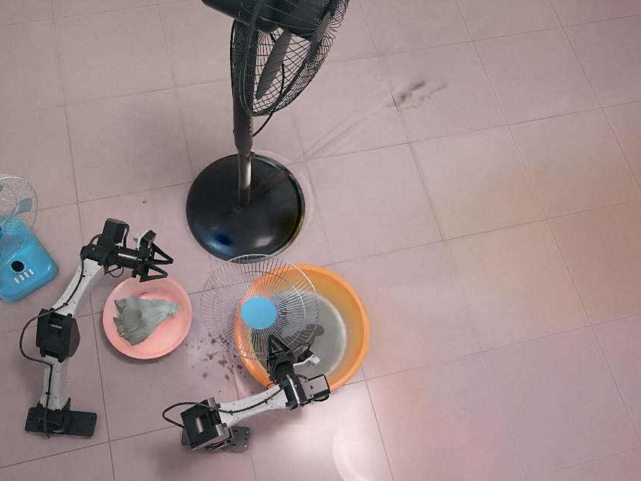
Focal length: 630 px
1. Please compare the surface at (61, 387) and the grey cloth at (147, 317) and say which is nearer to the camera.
The surface at (61, 387).
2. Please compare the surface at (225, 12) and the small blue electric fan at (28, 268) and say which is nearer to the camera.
The surface at (225, 12).
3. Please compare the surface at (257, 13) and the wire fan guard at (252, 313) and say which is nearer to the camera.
The surface at (257, 13).
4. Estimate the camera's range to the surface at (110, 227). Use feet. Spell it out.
Six feet.
